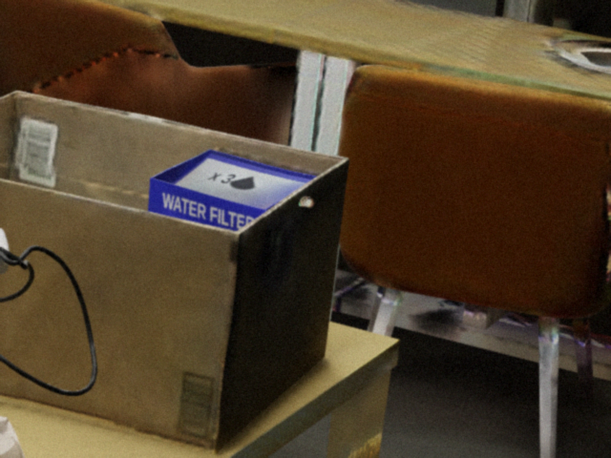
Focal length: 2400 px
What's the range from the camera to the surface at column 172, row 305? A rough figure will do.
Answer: Roughly 2.7 m
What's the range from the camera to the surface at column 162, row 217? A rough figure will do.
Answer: Roughly 2.7 m
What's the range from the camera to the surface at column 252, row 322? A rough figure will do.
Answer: Roughly 2.7 m
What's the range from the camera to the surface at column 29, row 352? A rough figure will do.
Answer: Roughly 2.8 m
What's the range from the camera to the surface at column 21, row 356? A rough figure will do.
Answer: Roughly 2.8 m
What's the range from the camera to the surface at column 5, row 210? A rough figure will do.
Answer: Roughly 2.7 m
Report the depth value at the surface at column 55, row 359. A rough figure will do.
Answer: Roughly 2.8 m
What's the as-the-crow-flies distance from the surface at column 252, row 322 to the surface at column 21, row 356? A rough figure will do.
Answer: Roughly 0.3 m
